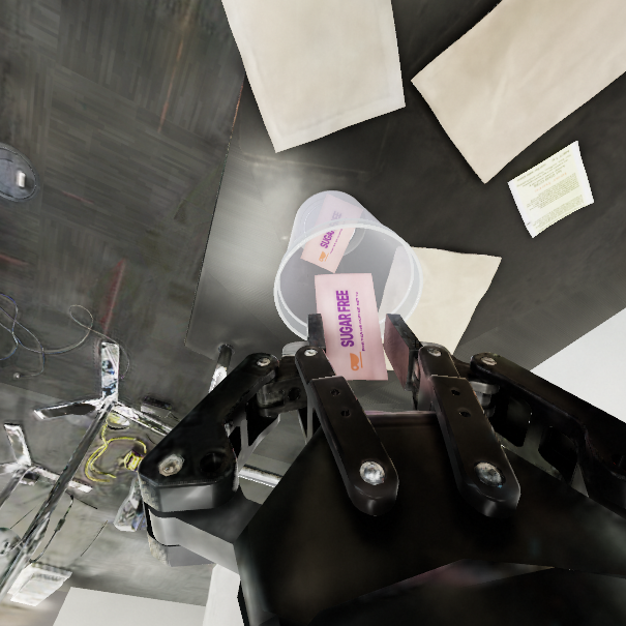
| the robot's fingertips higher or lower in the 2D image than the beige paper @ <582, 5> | lower |
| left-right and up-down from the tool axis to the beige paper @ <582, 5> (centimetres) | 16.2 right and 19.1 up |
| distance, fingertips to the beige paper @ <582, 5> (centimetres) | 26.8 |
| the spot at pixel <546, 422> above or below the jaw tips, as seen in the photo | below |
